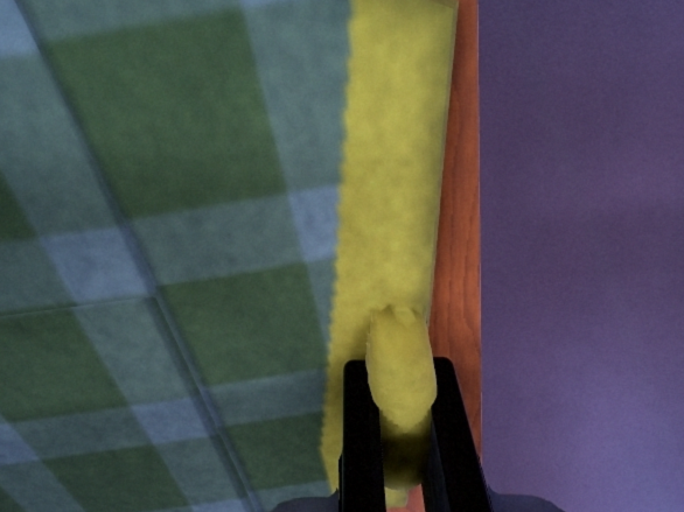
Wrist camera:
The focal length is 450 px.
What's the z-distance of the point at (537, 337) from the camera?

Approx. 23.7 cm.

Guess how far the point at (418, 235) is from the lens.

Approx. 7.6 cm.

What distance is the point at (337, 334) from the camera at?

Approx. 8.7 cm.

